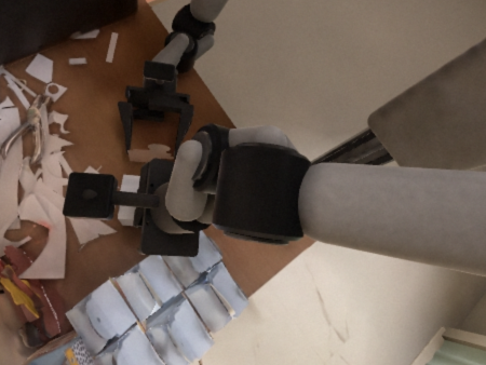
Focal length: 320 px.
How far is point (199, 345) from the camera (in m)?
0.398
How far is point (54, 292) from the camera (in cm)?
46.9
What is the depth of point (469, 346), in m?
1.395
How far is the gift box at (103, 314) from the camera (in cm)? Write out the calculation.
Physical span ≈ 6.4 cm
Edges: (87, 294), (120, 335)
Apparent span = sqrt((120 - 87)^2 + (335 - 294)^2) = 53 px
Distance from the camera = focal length * physical span / apparent span = 320 * 6.4 / 53 = 38.6 cm
